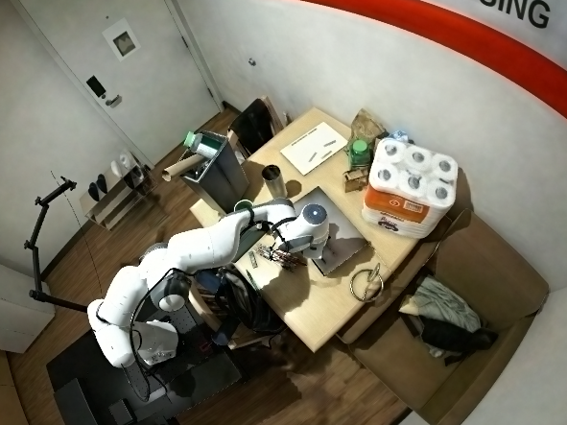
Prompt: Hey, which is nearer the camera, the grey cloth seen at (446, 302) or the shoe rack seen at (112, 181)?
Response: the grey cloth

Prompt: How far from the camera would you say the bottle seen at (202, 142) is?
Response: 38.7 inches

Prompt: Say the depth of the flat black box seen at (70, 397).
Response: 35.2 inches

Prompt: The black cloth seen at (437, 332) vs the surface at (525, 173): is the first one farther from the camera?
Response: yes

Prompt: So which is further, the surface at (293, 228) or the surface at (309, 55)?
Response: the surface at (309, 55)

Prompt: What's the camera's distance to the surface at (481, 312)?
Response: 43.1 inches

